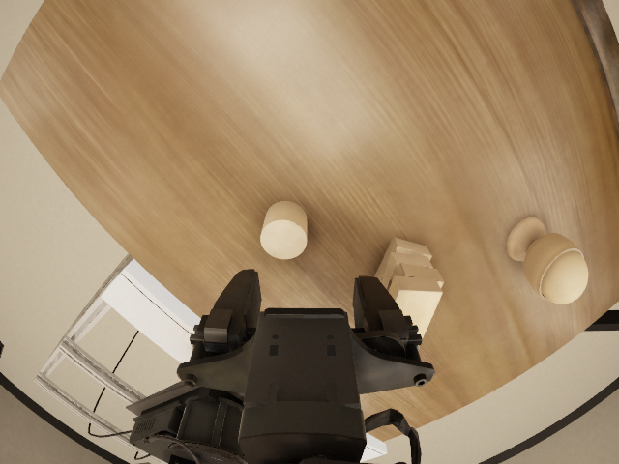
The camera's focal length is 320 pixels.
Seen from the camera, the light wooden egg cup at (530,248) lies at a depth of 197 millimeters.
The photo places the light wooden cylinder at (290,216) at a depth of 195 millimeters.
Relative to the camera, the wooden block at (397,247) sits at a depth of 217 millimeters.
The range from the camera to pixel (50,154) is 194 millimeters.
Measured from the camera, the closer of pixel (469,85) and pixel (132,234) is pixel (469,85).
Measured point to point, pixel (469,85) and the light wooden egg cup at (530,248) are 127 millimeters apart.
